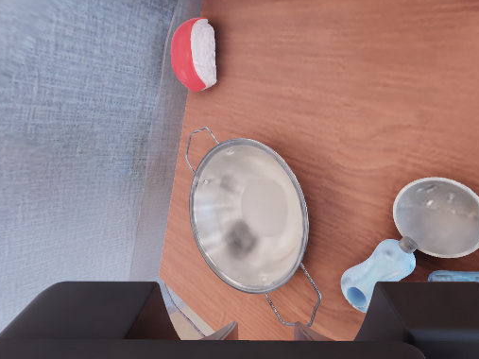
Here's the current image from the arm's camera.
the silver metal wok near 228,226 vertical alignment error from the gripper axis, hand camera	0.9 cm up
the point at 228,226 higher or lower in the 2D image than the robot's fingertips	higher
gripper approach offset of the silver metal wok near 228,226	8.0 cm
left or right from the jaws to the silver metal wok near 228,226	left
